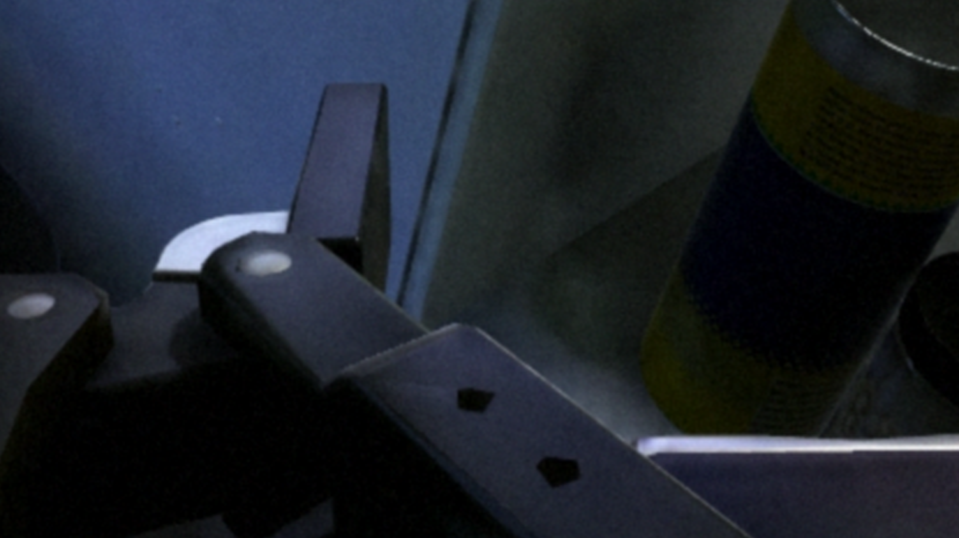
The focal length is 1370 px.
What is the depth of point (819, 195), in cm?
31.4
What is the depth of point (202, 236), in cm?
13.0
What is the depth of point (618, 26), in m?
0.36
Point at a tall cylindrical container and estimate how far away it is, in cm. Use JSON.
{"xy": [858, 35], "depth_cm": 29.4}
